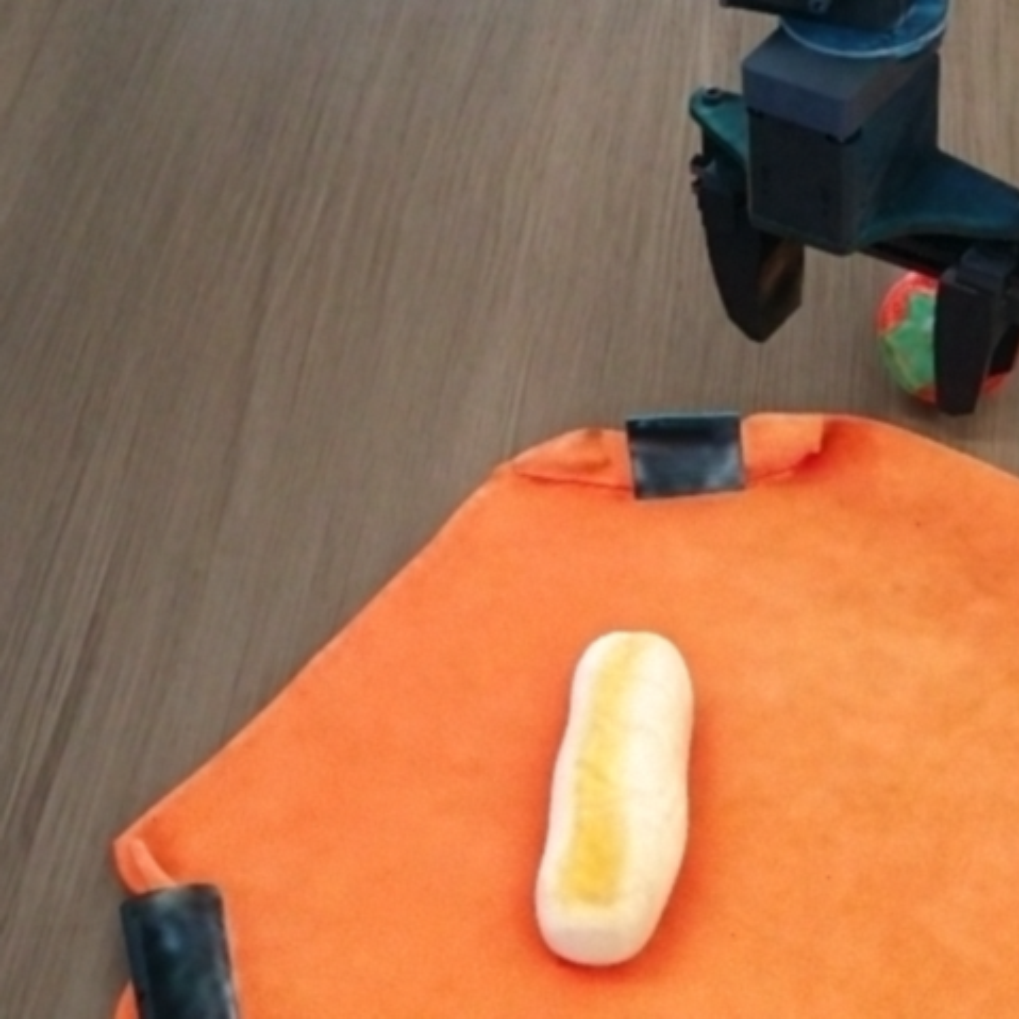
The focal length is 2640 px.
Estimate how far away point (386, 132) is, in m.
0.863
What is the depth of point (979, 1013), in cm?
61.2
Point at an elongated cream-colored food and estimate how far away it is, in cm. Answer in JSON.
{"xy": [622, 720], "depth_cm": 64.9}
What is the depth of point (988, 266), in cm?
63.6
